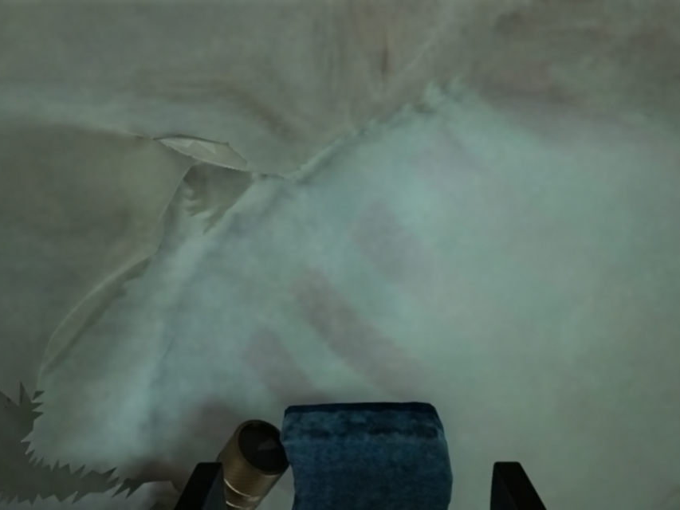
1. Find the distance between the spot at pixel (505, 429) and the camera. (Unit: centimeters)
Approximately 18.8 centimeters.
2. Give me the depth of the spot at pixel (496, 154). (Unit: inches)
The spot at pixel (496, 154) sits about 5.7 inches away.
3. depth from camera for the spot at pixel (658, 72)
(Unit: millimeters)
Roughly 121 millimeters.
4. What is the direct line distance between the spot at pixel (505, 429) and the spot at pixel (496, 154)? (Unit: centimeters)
Somewhere around 12.0 centimeters.
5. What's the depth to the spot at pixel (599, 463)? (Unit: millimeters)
Roughly 193 millimeters from the viewpoint.
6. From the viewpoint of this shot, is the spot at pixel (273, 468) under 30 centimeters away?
Yes.
